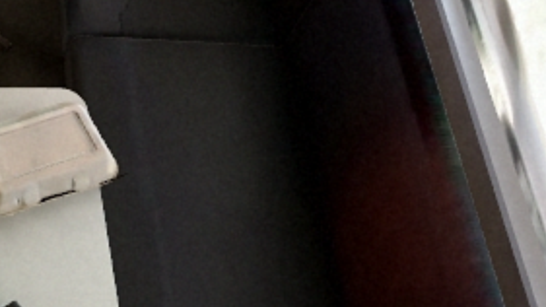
Report the depth value at the takeout container at (4, 170). I need it in meters. Leave out the unit.
1.62
Which one is closer to the lens, point (88, 26) or point (412, 103), in this image?
point (412, 103)
Quick one: depth of point (117, 35) in meters? Leave out the unit.
2.26
